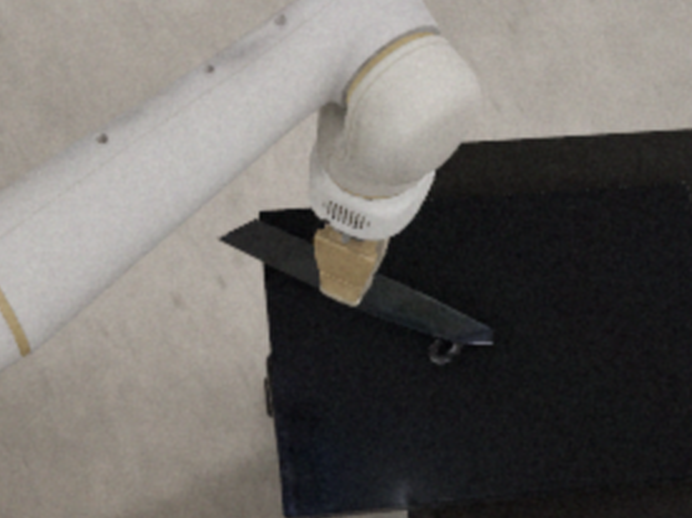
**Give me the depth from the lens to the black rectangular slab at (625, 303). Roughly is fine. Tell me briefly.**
About 143 cm.

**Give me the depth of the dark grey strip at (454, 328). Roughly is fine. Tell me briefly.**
About 138 cm.

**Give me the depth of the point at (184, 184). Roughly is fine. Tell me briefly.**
About 104 cm.

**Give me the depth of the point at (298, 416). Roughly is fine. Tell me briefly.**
About 137 cm.

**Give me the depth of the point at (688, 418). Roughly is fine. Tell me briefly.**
About 139 cm.

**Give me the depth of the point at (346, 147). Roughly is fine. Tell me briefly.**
About 113 cm.

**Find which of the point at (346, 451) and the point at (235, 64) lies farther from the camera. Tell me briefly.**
The point at (346, 451), it's more distant.

